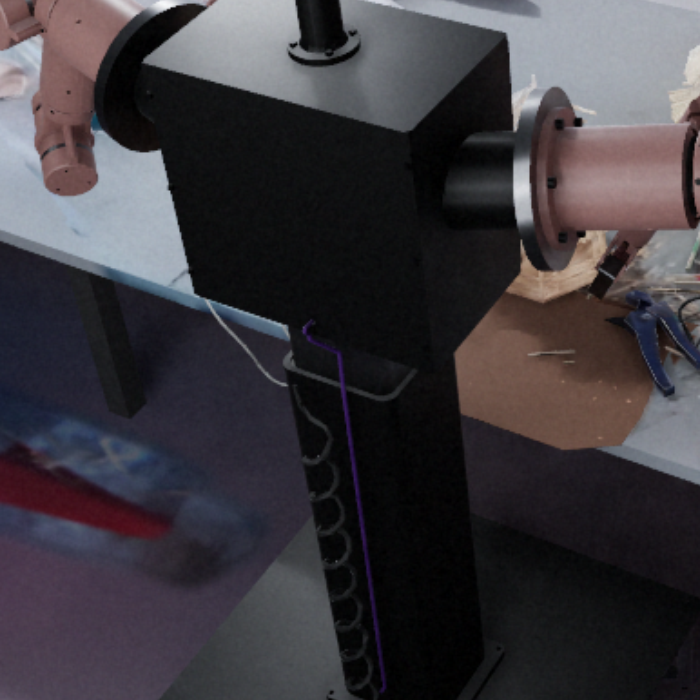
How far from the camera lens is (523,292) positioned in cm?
223.9

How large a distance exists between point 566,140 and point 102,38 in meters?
0.517

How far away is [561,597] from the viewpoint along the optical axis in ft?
7.182

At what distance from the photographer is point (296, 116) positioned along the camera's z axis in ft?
4.760

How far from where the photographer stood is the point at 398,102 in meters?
1.424

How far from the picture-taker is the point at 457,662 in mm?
2038

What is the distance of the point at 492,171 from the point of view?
1.451 m

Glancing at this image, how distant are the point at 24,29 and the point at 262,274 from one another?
1.228 ft

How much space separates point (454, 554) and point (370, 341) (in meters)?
0.433

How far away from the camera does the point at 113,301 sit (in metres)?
2.905

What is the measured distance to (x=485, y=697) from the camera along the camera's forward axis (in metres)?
2.082

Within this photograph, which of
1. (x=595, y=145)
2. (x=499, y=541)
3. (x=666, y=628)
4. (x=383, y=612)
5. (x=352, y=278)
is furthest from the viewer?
(x=499, y=541)

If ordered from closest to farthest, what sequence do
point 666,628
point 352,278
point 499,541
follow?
point 352,278 → point 666,628 → point 499,541

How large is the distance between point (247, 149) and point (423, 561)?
574 millimetres

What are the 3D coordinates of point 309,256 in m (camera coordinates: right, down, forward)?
(-0.039, -0.089, 1.562)

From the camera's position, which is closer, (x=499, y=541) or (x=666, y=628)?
(x=666, y=628)

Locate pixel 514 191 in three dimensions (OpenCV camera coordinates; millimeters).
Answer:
(142, -137, 1404)

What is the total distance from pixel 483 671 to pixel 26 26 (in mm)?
980

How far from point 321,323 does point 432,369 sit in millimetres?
127

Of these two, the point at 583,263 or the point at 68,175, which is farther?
the point at 583,263

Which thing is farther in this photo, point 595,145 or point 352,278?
point 352,278

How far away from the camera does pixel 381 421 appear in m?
1.696

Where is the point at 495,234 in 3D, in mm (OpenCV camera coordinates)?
(143, -113, 1593)
